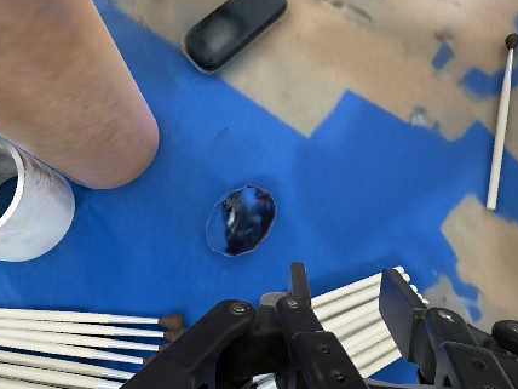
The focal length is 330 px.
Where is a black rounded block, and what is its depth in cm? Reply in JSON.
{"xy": [237, 19], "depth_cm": 34.0}
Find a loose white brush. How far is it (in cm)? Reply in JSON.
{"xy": [499, 137], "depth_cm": 31.6}
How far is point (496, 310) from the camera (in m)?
0.277
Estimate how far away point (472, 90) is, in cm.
34.1
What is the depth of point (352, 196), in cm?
30.5
